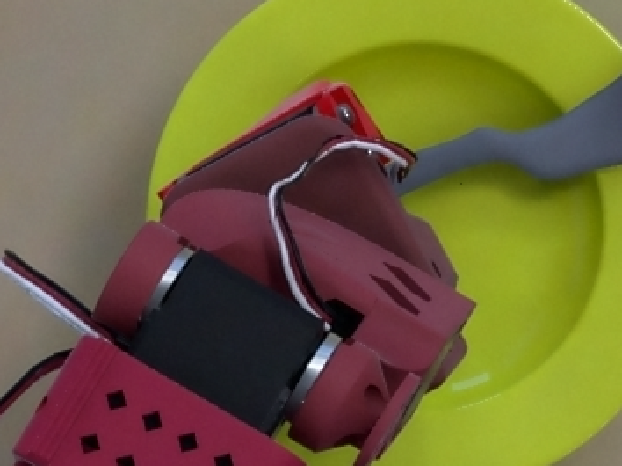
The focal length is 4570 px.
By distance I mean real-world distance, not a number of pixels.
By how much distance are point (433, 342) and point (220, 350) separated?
5.3 centimetres

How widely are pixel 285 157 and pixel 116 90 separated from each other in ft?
0.558

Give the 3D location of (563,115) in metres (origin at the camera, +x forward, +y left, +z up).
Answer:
(1.068, -0.059, 0.028)

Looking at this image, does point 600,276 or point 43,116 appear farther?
point 43,116

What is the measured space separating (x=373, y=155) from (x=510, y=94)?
109mm

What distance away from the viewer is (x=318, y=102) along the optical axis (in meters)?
0.983

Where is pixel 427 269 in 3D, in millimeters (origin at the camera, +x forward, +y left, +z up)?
(973, -25, -8)

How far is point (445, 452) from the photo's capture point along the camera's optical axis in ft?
3.484

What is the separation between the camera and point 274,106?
1.072 m

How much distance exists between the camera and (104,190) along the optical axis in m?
1.134

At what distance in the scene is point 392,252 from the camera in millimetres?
972

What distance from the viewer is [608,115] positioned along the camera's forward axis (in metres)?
1.066

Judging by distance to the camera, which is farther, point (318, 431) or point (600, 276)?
point (600, 276)

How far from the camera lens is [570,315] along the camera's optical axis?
1071 mm

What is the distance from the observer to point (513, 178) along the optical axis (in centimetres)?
108.0

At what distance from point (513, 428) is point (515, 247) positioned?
0.045 metres
